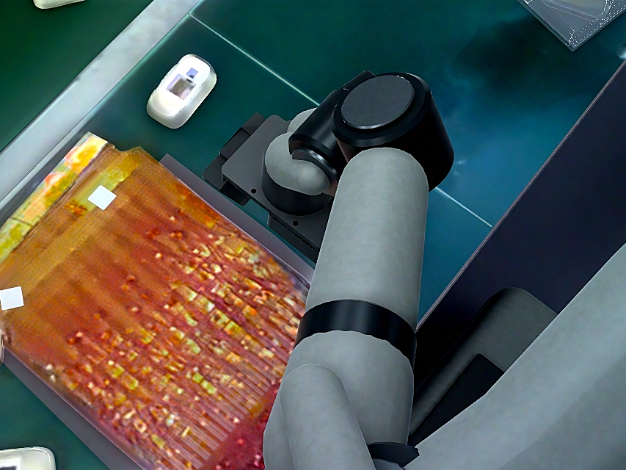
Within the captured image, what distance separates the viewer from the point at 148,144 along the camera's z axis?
1.169 meters

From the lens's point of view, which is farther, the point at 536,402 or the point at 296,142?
the point at 296,142

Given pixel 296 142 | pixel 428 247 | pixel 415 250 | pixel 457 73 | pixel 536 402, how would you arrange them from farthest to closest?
pixel 457 73, pixel 428 247, pixel 296 142, pixel 415 250, pixel 536 402

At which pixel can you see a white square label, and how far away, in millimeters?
(101, 197), 1123 millimeters

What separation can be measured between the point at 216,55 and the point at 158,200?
0.602 feet

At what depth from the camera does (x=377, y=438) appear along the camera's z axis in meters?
0.555

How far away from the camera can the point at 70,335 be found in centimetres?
106.9

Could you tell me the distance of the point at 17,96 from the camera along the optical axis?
3.892ft

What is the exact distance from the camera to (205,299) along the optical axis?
3.578 feet

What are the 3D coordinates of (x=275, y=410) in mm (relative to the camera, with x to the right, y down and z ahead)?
(-18, 87, 575)

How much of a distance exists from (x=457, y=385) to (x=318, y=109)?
3.137 feet

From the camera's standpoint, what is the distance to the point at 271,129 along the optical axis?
2.898 ft

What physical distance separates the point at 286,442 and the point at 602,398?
15.1 cm

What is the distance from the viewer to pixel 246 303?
109.1cm

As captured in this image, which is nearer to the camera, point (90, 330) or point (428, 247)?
point (90, 330)

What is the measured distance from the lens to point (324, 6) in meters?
1.245

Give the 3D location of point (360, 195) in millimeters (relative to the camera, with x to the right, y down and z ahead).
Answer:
(27, -22, 655)

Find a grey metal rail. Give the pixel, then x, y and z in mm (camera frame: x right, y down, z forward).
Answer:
(65, 121), at (-249, -114, 1172)

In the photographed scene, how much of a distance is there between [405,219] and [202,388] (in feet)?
1.510
